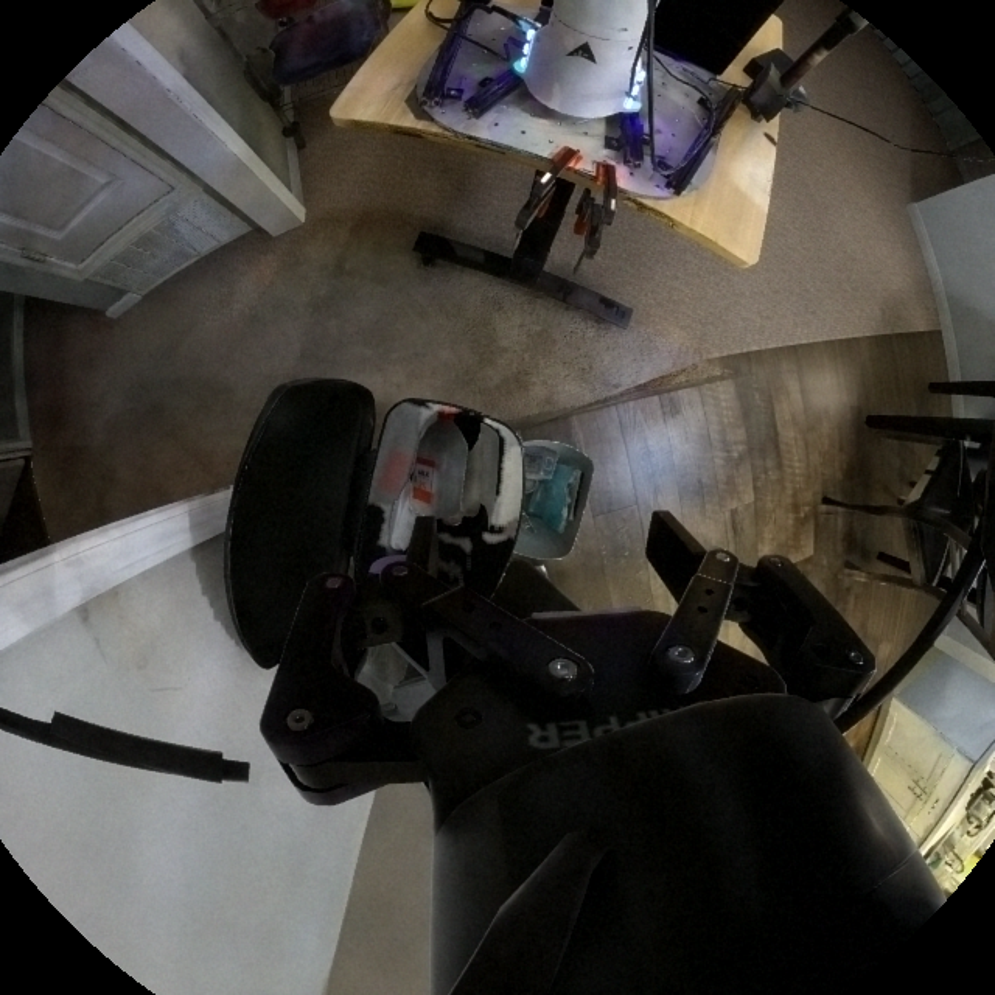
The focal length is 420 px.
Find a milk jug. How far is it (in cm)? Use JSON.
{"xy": [440, 457], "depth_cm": 92.8}
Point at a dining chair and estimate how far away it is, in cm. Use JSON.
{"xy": [932, 498], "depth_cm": 84.2}
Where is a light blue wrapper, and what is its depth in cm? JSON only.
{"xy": [554, 499], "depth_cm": 115.3}
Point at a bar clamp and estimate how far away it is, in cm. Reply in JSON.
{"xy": [591, 221], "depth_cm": 49.3}
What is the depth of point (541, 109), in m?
0.405
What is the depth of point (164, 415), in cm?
118.0
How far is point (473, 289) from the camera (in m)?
1.156
